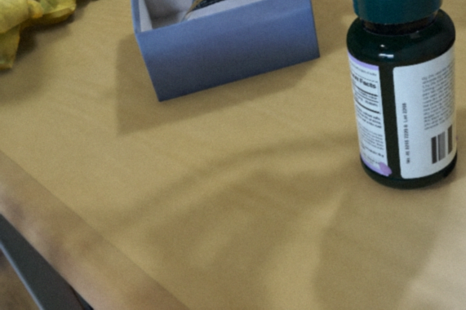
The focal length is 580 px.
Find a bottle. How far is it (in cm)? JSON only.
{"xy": [423, 127], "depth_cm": 27.5}
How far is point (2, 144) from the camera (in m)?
0.418
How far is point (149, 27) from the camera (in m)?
0.513
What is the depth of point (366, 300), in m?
0.251
